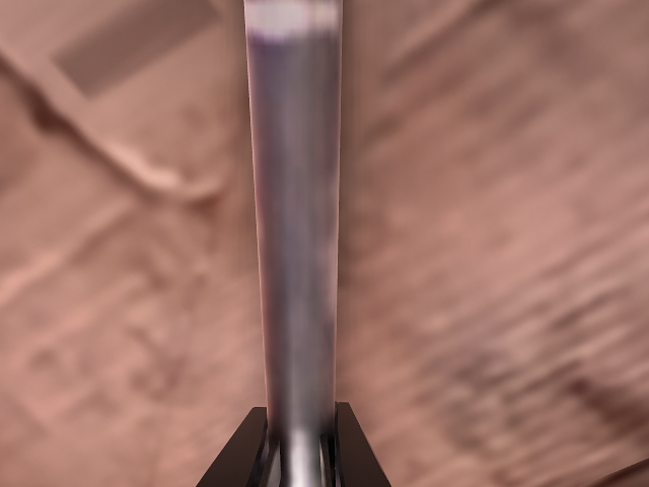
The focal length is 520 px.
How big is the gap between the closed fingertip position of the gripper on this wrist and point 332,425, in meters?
0.02

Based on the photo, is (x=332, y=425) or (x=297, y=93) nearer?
(x=297, y=93)

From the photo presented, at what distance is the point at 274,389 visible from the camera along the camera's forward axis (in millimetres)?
84

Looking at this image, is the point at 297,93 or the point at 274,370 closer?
the point at 297,93

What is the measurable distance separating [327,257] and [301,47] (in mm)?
29

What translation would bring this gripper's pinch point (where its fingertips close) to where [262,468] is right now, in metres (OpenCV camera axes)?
(-0.007, -0.003, -0.021)

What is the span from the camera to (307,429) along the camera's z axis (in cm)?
8.6

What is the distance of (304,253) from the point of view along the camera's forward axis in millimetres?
72

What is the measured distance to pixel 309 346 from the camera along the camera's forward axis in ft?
0.26

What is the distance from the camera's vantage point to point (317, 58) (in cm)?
6.2

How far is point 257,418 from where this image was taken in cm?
9.7

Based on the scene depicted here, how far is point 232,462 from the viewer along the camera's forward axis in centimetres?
8.1

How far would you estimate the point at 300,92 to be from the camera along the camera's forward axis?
0.06m

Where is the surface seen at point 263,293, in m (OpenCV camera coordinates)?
(-0.009, 0.008, 0.078)

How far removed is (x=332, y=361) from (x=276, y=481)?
0.02 metres

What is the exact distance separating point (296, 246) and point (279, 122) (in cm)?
1.7

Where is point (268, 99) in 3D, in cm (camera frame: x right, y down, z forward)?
(-0.7, -1.8, 6.4)

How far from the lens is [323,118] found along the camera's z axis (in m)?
0.07

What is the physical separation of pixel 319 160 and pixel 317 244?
1.2 centimetres

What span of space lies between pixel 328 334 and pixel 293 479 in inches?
1.19

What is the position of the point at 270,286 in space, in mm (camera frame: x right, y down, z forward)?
(-8, 6, 76)
